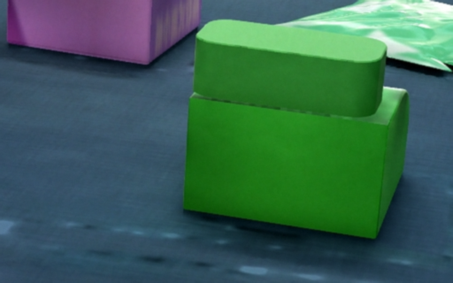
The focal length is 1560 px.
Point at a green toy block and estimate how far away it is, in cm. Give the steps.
Location: (247, 132)
Opposite edges: (283, 224), (309, 30)
Span in pixels = √((309 - 283)² + (224 - 30)²) = 196 px
Actual span ≈ 6.3 cm
Depth = focal length · actual span / span in pixels = 1560 · 6.3 / 196 = 50.1 cm
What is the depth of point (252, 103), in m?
0.490
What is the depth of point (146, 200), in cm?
51.1
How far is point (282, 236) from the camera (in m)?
0.491
